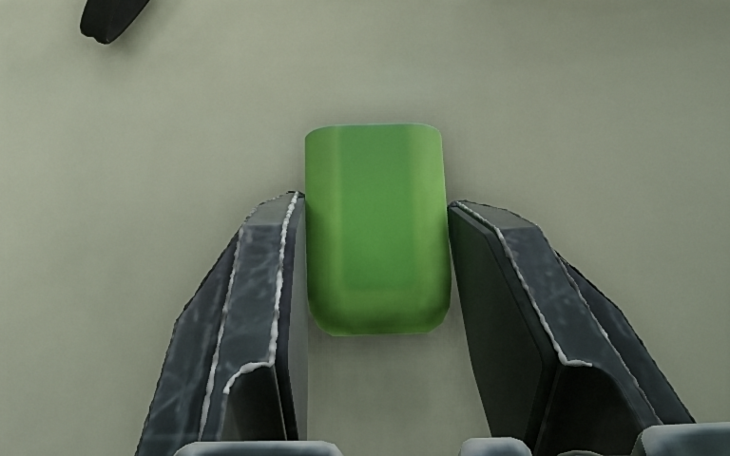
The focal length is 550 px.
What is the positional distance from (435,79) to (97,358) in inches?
3.73

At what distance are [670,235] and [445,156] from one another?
0.052 m

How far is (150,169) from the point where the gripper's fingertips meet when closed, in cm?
5.1

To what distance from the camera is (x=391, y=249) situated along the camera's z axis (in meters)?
0.095

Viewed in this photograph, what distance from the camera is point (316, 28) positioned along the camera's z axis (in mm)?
128

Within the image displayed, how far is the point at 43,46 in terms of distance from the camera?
0.126 metres

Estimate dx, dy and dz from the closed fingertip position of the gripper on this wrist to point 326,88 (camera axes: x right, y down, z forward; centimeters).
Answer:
(-1.1, -3.0, 1.6)

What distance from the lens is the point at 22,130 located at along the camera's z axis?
0.121 meters

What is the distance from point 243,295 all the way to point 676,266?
9.8 centimetres

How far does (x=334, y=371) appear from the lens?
11.1 cm

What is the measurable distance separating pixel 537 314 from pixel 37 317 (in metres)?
0.101

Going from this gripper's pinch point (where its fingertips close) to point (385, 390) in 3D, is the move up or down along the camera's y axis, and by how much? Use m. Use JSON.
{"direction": "down", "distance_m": 0.035}

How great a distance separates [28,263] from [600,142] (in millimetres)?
127

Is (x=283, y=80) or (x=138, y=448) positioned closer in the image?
(x=138, y=448)

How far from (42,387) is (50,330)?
1.1cm

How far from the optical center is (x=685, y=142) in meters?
0.124

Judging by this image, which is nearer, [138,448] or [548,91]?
[138,448]

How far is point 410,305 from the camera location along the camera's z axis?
9.3 cm

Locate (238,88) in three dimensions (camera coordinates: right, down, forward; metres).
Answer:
(-0.029, -0.032, 0.124)

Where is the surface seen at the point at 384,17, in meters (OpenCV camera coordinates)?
(0.005, -0.050, 0.129)

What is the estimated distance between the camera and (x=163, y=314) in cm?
11.3

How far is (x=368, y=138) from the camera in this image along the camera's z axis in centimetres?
10.0

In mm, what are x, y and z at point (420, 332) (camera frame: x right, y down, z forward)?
(10, 18, 96)

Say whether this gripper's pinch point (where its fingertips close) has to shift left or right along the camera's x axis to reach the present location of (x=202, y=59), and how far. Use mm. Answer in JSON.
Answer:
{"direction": "left", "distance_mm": 39}
